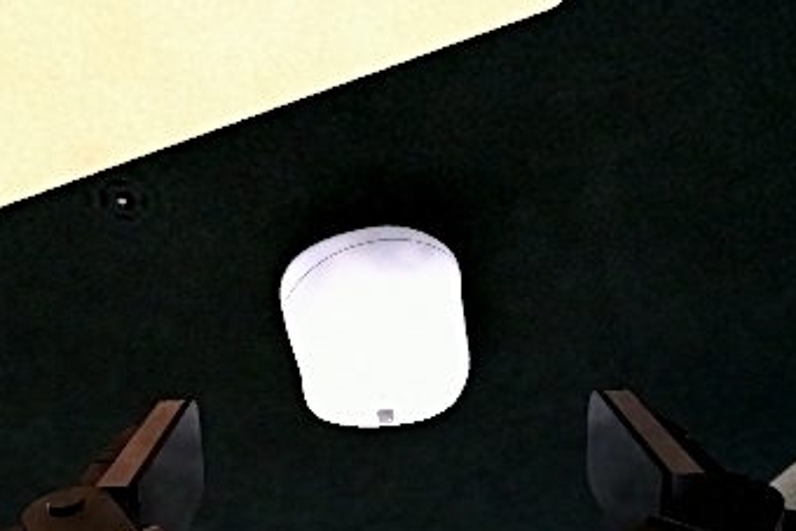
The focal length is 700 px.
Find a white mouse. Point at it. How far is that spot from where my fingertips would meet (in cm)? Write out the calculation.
Where the fingertips would meet: at (393, 429), depth ≈ 15.2 cm
White mouse: at (347, 319), depth ≈ 20.7 cm
Forward = object depth - fingertip depth = 20.7 - 15.2 = 5.5 cm
Right of the fingertips ≈ -1.2 cm
Down from the fingertips ≈ -2.1 cm
Distance = √(forward² + right² + down²) = √(5.5² + (-1.2)² + (-2.1)²) = 6.0 cm
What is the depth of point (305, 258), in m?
0.219
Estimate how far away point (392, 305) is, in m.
0.204
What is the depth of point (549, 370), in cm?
28.3
